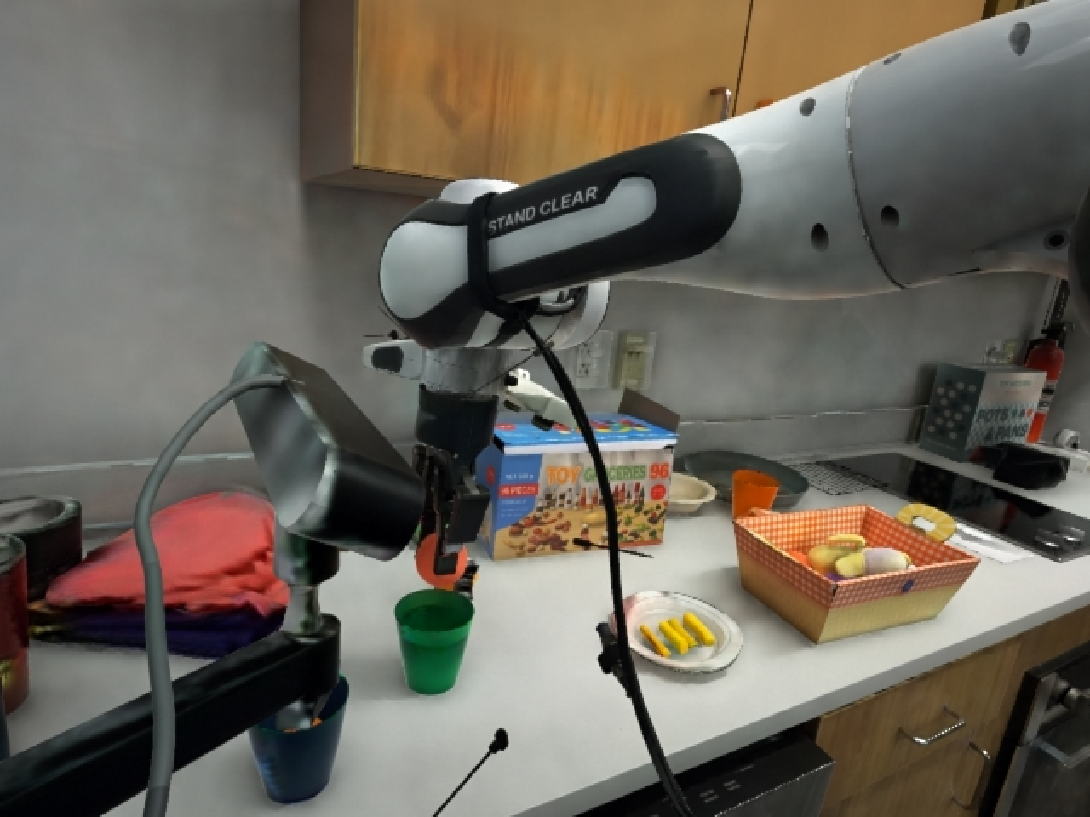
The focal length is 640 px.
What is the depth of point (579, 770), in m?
0.563
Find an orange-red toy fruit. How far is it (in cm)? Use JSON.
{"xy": [428, 557], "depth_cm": 60.5}
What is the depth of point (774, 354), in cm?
143.4
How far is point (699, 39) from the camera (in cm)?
72.9
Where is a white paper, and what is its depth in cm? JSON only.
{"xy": [968, 538], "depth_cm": 114.9}
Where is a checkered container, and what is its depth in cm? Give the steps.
Position in the image: (847, 599)
Endpoints: (740, 585), (980, 558)
Span in the image = √((980 - 740)² + (585 - 558)²) = 242 px
True span ≈ 30.7 cm
Depth = focal length · true span / span in the image = 640 · 30.7 / 242 = 81.2 cm
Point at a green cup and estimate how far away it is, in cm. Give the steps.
Position in the image: (421, 625)
Endpoints: (398, 642), (466, 642)
Span in the image = 466 - 398 = 68 px
True span ≈ 6.5 cm
Depth = focal length · true span / span in the image = 640 · 6.5 / 68 = 61.2 cm
